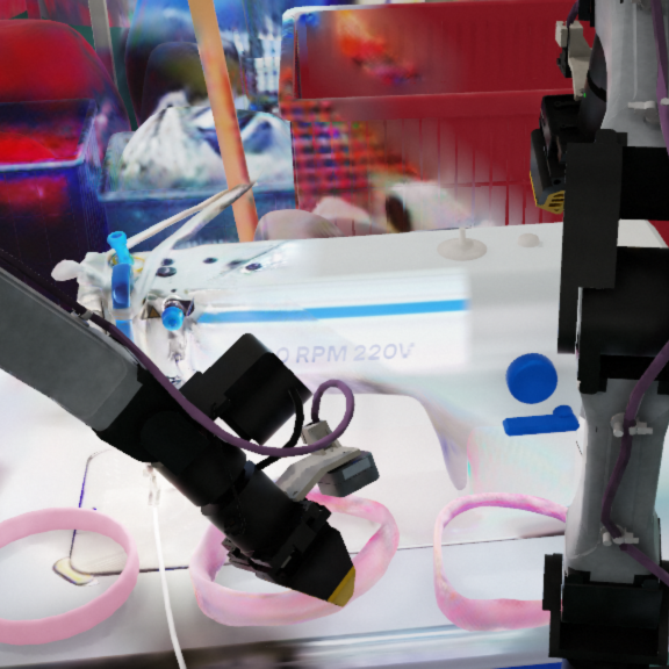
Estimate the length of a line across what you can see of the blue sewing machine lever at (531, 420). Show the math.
Real size ~ 6.8 cm
Edge pixels: (501, 423), (577, 417)
Apparent size = sqrt((577 - 501)**2 + (423 - 417)**2) = 76 px
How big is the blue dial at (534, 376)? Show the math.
Real size ~ 4.4 cm
Edge pixels: (507, 386), (556, 370)
Apparent size = sqrt((556 - 507)**2 + (386 - 370)**2) = 52 px
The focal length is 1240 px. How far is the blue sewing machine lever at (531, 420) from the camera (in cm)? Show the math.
Depth = focal length * real size / apparent size = 1240 * 6.8 / 76 = 110.9 cm
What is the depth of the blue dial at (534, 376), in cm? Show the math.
Depth = focal length * real size / apparent size = 1240 * 4.4 / 52 = 104.9 cm
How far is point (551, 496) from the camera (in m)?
1.163
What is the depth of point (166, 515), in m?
1.155
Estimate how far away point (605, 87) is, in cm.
87.7
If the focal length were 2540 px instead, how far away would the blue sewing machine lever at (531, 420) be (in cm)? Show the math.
Depth = focal length * real size / apparent size = 2540 * 6.8 / 76 = 227.3 cm
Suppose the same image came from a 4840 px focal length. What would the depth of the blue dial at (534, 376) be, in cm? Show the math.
Depth = focal length * real size / apparent size = 4840 * 4.4 / 52 = 409.5 cm
